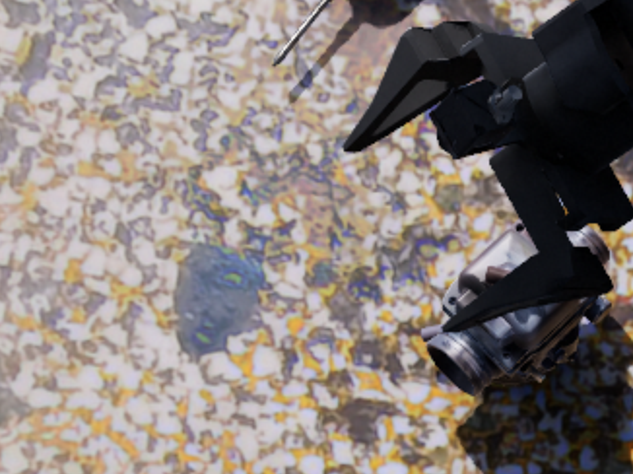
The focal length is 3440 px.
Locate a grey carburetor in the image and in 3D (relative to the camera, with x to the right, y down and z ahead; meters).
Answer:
(461, 354), at (0.078, 0.063, 1.845)

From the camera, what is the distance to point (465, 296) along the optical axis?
71.93 inches

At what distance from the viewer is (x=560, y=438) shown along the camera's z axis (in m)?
1.90

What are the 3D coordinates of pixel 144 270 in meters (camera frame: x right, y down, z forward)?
(-0.097, 0.019, 1.942)

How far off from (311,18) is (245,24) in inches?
1.81

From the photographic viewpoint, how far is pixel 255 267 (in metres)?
1.94

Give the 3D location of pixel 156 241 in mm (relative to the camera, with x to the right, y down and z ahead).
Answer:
(-91, 3, 1948)

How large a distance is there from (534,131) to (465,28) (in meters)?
0.10

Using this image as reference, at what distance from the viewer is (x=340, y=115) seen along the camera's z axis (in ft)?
6.48

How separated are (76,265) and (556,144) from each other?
433 mm

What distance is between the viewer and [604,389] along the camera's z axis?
191.3cm

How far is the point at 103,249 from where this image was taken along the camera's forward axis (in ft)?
6.39

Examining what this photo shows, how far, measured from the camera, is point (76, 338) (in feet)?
6.33

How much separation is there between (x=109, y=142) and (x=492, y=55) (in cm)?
42.1

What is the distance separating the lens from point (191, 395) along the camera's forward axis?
1.92m
